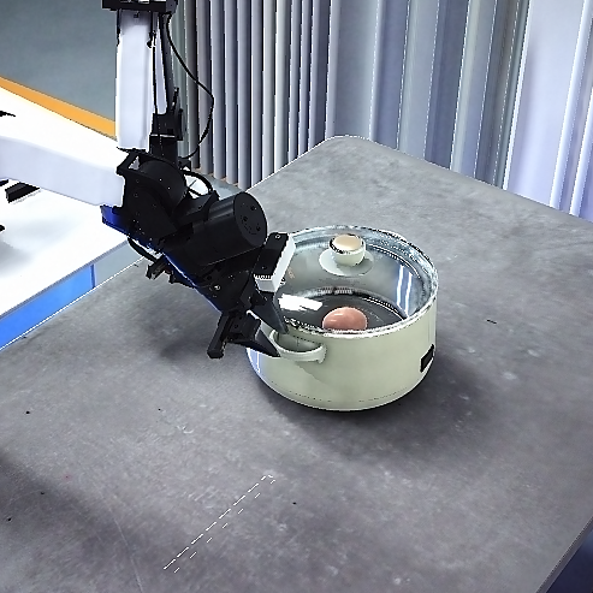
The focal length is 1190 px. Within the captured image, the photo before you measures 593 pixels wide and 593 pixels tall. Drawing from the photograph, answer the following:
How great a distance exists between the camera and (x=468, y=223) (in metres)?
1.882

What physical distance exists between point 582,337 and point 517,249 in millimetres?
227

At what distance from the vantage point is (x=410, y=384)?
58.77 inches

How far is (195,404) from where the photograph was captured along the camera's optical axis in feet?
4.953

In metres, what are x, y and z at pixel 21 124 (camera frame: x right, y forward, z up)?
(-0.297, 1.280, 0.186)

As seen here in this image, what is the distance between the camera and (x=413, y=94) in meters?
2.875

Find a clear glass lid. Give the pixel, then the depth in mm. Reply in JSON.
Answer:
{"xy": [381, 284], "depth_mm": 1462}

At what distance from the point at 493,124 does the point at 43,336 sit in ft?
4.863

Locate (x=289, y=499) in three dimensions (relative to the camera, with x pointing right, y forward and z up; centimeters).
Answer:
(-0.8, 137.7, -23.6)

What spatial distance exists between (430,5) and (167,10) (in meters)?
1.300

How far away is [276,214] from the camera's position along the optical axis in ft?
6.198

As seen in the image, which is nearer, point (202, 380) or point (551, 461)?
point (551, 461)

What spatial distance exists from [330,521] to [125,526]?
0.758 feet

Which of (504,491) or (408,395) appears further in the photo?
(408,395)

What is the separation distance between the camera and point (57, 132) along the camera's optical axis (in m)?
1.276

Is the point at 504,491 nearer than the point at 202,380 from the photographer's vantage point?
Yes

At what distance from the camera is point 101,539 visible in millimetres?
1320

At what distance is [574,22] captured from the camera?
8.171 ft
